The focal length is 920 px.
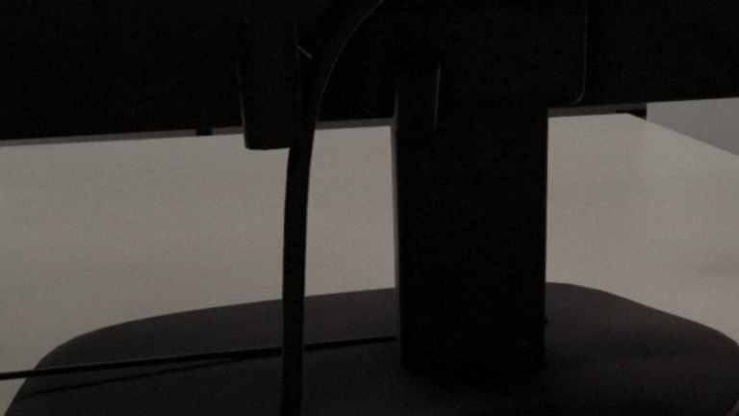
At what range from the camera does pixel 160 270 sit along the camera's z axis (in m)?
0.453

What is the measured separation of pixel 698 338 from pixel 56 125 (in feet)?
0.757

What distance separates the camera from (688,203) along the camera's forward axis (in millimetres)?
541

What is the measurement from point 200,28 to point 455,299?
115 millimetres

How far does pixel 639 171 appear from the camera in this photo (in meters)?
0.625

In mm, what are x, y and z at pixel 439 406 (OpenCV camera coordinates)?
(21, 60, 278)

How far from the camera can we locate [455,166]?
28.3cm

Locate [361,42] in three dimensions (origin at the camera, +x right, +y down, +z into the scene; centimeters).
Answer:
(-0.2, -4.9, 27.2)

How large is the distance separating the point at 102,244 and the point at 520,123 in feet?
0.967

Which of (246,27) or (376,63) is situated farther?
(376,63)

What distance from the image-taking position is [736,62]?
29.3cm

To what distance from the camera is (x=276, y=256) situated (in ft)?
1.536

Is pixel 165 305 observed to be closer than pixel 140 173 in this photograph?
Yes

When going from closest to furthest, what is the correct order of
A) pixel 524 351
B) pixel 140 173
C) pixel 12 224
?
pixel 524 351 → pixel 12 224 → pixel 140 173

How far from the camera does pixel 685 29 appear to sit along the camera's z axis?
0.947ft

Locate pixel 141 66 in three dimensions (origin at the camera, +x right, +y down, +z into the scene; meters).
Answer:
(-0.068, -0.042, 0.274)

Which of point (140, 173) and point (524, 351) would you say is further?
point (140, 173)

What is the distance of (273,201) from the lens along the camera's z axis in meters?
0.579

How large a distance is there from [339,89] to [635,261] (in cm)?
21.9

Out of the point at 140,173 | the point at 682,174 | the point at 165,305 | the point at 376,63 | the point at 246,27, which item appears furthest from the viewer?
the point at 140,173

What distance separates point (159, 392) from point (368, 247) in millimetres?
195

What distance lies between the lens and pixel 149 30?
27.2 centimetres

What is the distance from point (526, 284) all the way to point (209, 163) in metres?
0.448
